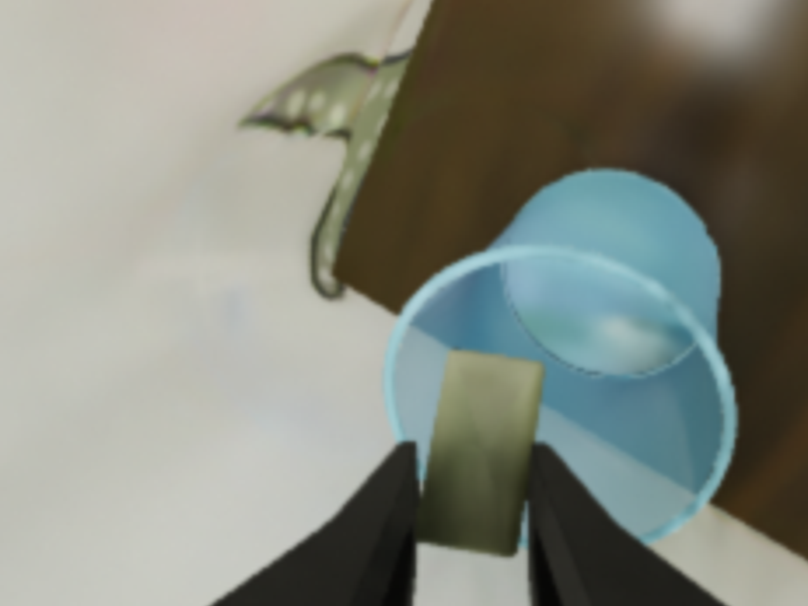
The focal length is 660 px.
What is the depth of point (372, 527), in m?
0.078
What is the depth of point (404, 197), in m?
0.254
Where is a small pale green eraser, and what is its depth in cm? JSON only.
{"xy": [491, 443], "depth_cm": 11.5}
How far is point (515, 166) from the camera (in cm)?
23.1
